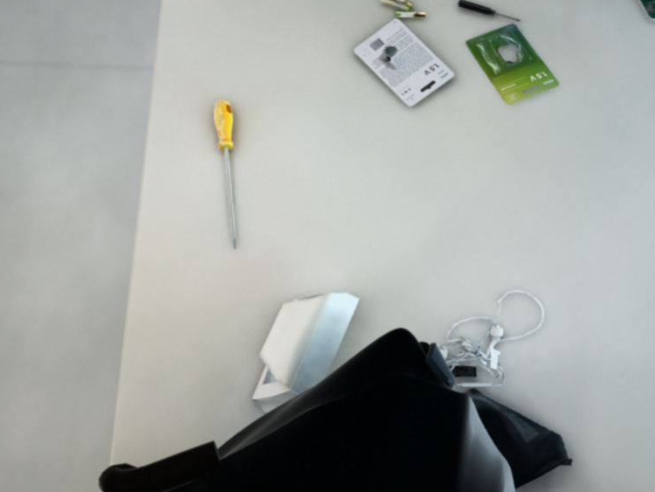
Measure how far the white battery blister pack seen at x=403, y=54 and the white box seen at x=309, y=351 are from each other. In metres, please.
0.50 metres
Using depth, how far is the yellow handled screwdriver seen at x=222, y=109 from the white earphones seen at x=495, y=329 in metres?
0.46 metres
Is the point at x=538, y=461 less than 0.9 metres from the camera? True or false?
false
Report the depth value at the yellow handled screwdriver seen at x=222, y=109. In metres, please.
1.99 metres
Find the real distance, not the image one, between the green battery blister pack seen at x=539, y=71 and the point at x=582, y=265. In metres, please.
0.31 metres
what depth is the green battery blister pack seen at x=539, y=71 at
In metres, please.
2.07 metres
